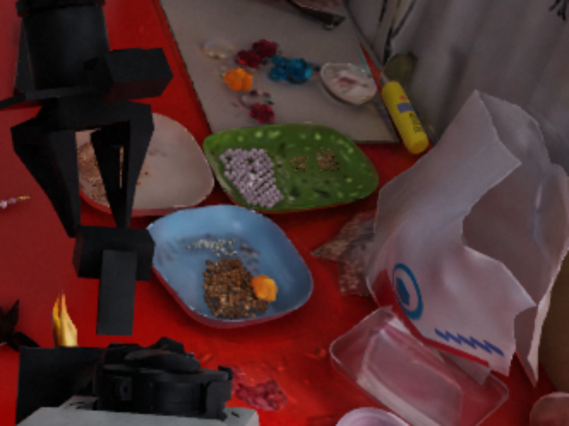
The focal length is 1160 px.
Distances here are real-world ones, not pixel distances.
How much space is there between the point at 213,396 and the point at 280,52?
2.666ft

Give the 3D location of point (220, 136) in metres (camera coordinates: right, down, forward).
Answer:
(-0.063, -0.075, 1.133)

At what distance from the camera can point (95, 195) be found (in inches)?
40.78

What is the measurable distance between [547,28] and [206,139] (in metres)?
0.332

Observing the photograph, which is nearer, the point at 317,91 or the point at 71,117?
the point at 71,117

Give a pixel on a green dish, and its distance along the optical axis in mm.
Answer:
[281,141], 1174 mm

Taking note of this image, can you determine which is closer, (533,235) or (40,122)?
(40,122)

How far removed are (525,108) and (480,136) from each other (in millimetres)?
83

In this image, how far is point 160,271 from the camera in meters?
0.987

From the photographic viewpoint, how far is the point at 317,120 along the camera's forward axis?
122.2 centimetres

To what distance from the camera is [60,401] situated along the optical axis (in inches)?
25.40

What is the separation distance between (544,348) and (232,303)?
28.8 cm

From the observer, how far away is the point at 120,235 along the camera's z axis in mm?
668

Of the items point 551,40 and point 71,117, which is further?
point 551,40

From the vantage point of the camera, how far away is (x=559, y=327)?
1.026m

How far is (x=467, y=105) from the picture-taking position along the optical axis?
1.069 m

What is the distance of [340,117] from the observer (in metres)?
1.239

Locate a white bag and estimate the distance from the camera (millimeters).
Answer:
[461,308], 923 millimeters

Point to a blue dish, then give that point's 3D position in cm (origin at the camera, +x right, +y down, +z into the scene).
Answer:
[189, 224], at (-8.5, 1.1, 102.8)

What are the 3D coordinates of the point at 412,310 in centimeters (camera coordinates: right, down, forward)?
(10.5, 8.1, 96.0)
